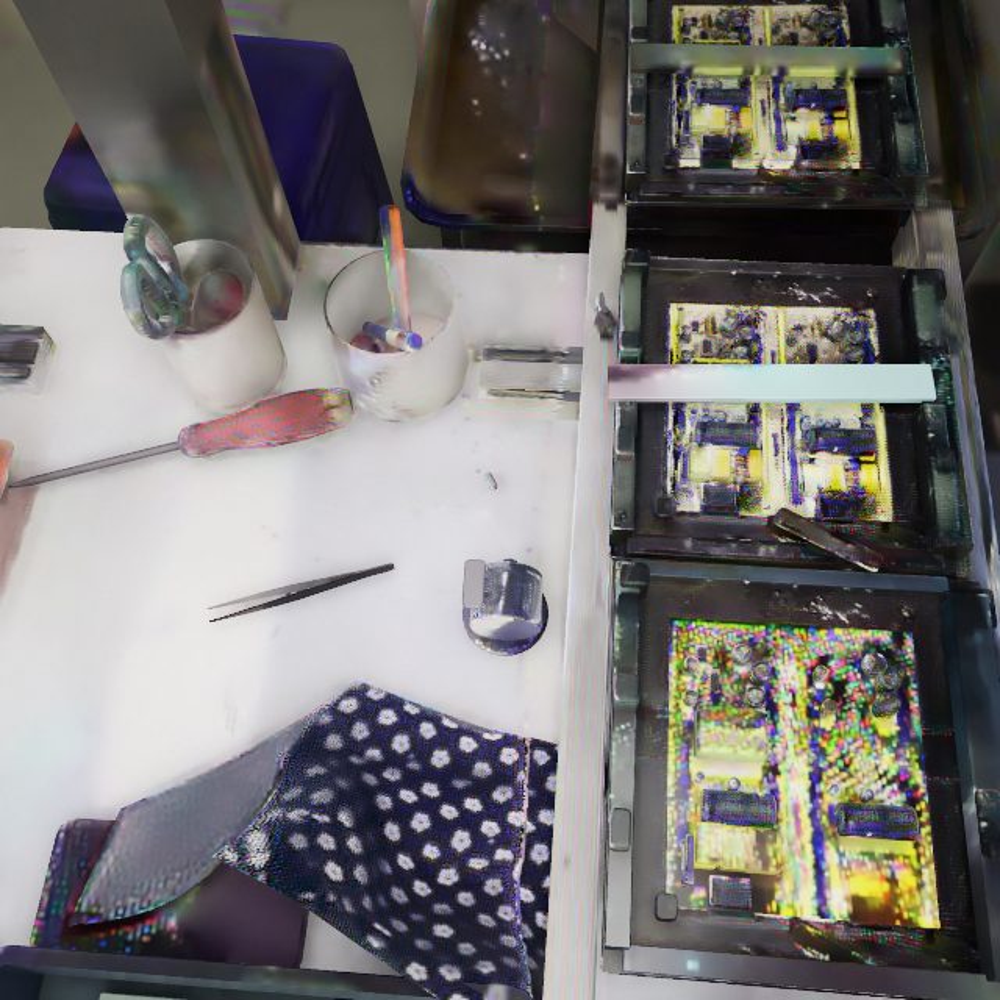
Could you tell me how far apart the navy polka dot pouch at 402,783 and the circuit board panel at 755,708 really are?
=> 206 mm
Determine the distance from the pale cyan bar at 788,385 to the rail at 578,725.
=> 235 mm
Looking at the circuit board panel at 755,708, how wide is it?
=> 130 mm
